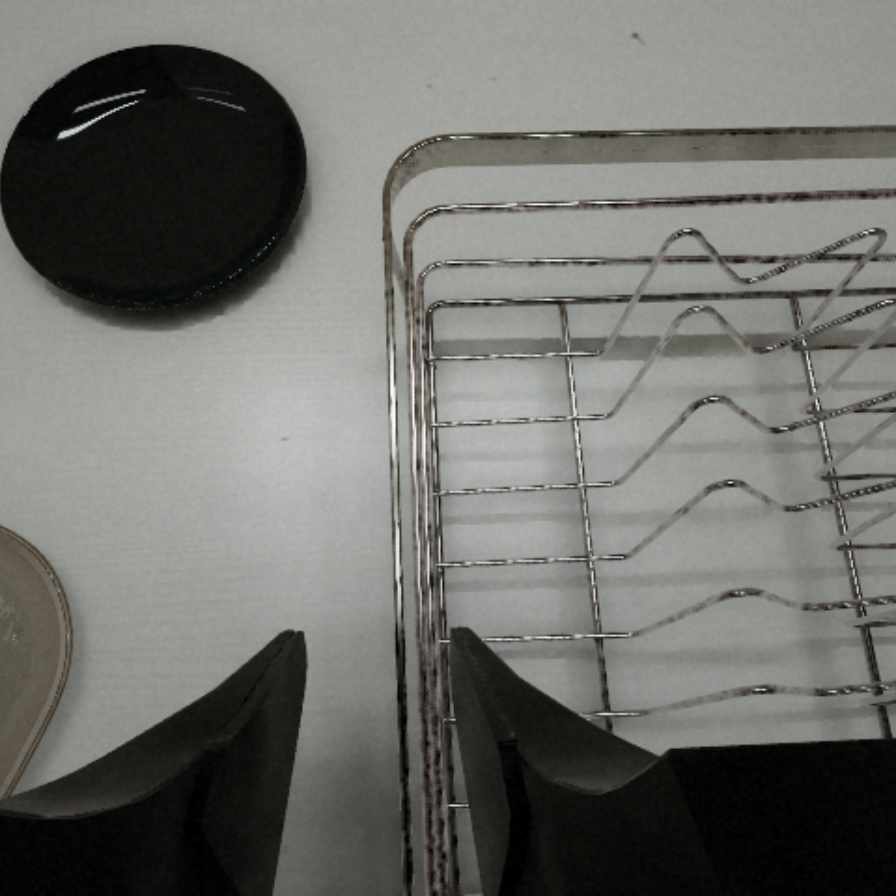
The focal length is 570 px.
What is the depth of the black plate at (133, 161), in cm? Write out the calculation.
Real span ≈ 15.4 cm
Opposite edges: (5, 225), (300, 127)
Apparent span = √((300 - 5)² + (225 - 127)²) = 311 px
Distance from the camera = focal length × real span / apparent span = 570 × 15.4 / 311 = 28.2 cm
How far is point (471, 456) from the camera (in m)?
0.275
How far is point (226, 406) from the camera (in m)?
0.278
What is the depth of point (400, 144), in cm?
31.4
